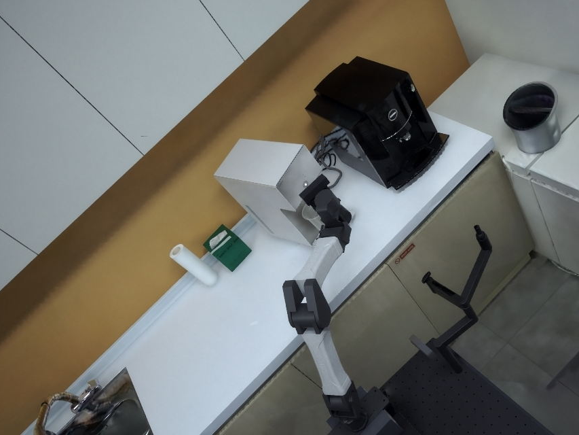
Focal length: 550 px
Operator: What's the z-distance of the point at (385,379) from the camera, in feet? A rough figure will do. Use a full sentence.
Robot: From where the picture was taken, the point at (385,379) is about 7 ft away.
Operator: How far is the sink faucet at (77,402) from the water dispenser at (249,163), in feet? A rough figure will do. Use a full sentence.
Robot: Going straight from the sink faucet at (77,402) to the water dispenser at (249,163) covers 4 ft.
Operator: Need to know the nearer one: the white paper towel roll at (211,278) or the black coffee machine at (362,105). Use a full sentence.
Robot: Out of the white paper towel roll at (211,278) and the black coffee machine at (362,105), closest to the camera is the black coffee machine.
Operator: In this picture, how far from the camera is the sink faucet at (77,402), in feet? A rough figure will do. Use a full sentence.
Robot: The sink faucet at (77,402) lies at roughly 7 ft from the camera.
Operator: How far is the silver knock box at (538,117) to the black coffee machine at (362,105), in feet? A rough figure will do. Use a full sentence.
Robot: The silver knock box at (538,117) and the black coffee machine at (362,105) are 2 ft apart.
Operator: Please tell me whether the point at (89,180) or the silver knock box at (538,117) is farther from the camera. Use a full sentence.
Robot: Comparing how far the point at (89,180) and the silver knock box at (538,117) are from the camera, the farther is the silver knock box at (538,117).
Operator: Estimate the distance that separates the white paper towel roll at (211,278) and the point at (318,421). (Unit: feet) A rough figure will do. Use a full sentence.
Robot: The 3D distance between the white paper towel roll at (211,278) and the point at (318,421) comes to 2 ft.
